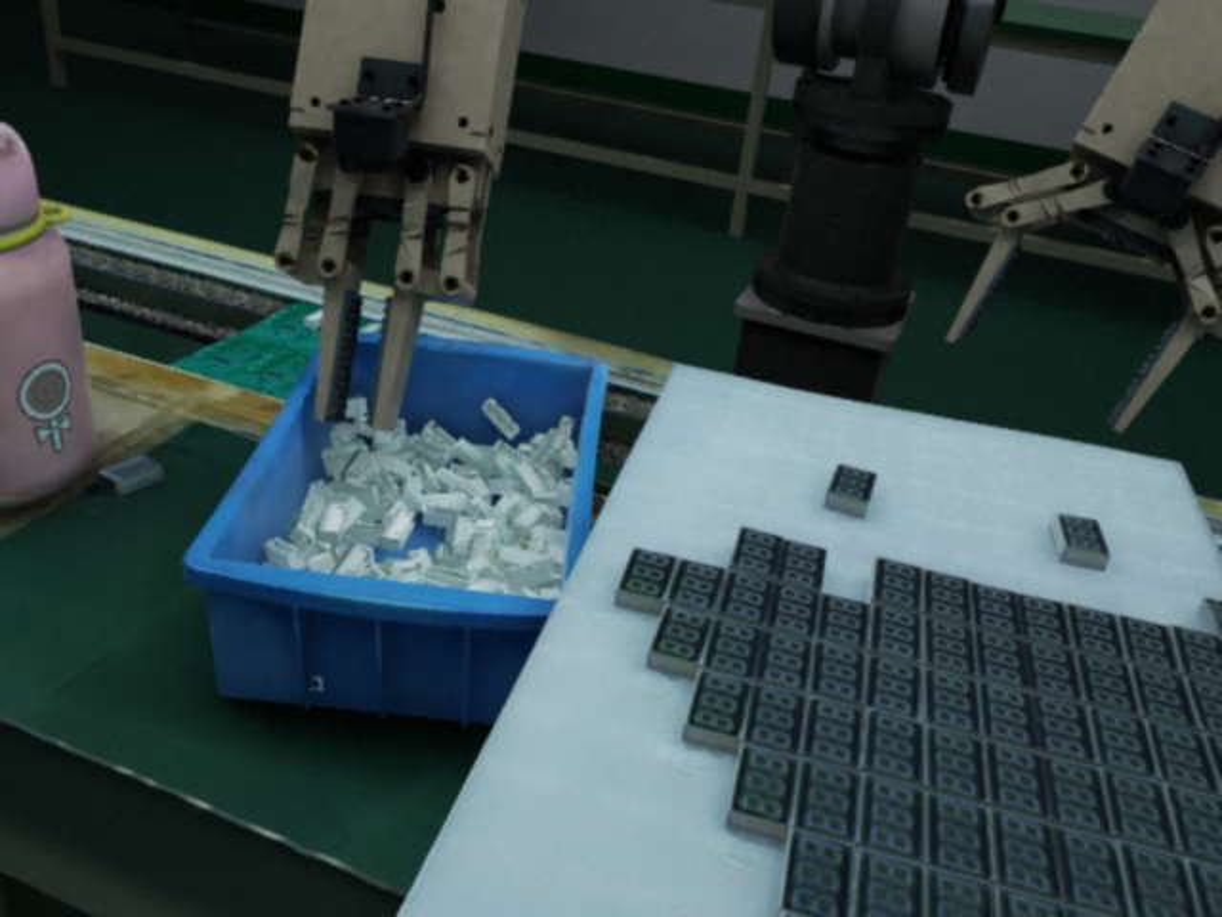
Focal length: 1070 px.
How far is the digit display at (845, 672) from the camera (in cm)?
30.3
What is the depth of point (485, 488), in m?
0.490
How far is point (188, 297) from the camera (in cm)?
75.8
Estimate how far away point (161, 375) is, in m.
0.583
